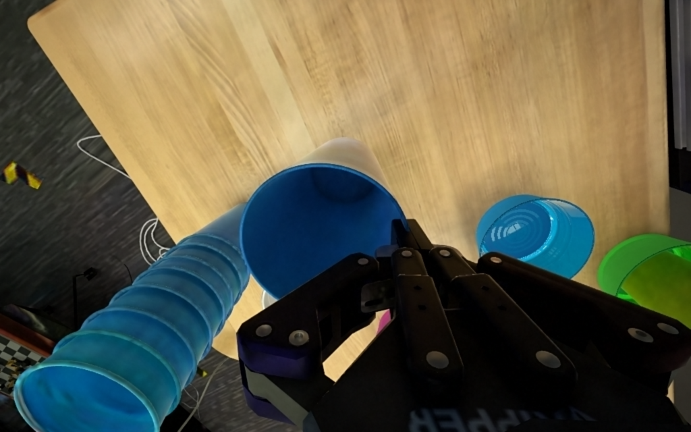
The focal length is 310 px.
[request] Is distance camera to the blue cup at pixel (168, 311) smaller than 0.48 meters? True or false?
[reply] True
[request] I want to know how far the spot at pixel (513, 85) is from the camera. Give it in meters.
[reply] 0.320
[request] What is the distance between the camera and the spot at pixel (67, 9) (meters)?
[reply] 0.315
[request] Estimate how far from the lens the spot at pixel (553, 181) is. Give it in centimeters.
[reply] 35.6
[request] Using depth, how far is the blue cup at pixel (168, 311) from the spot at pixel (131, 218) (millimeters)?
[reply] 1587
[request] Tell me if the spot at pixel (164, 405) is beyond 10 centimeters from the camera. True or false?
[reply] True
